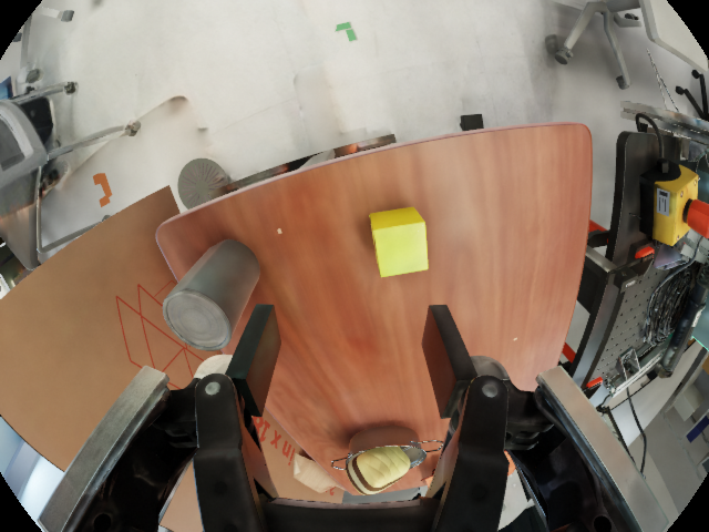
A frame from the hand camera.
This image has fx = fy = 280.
How far back from the lens is the yellow stop box located at (660,222)?
roughly 18.6 cm

Camera distance of the yellow cube located at (399,245)?
roughly 15.3 cm

How far from the yellow stop box located at (660,222) is the yellow cube located at (399,245)?
roughly 33.6 cm

Need depth of the yellow striped toy located at (388,463) from the camera.
roughly 25.9 cm

If you measured from the camera, would the metal pot located at (369,437) or the grey cylinder located at (215,292) be closer?
the grey cylinder

depth of pixel (402,378)
roughly 25.1 cm

Which is nearest the camera out of pixel (276,470) and pixel (171,326)?
pixel (171,326)

the camera and pixel (352,295) less than 10 cm apart?
no

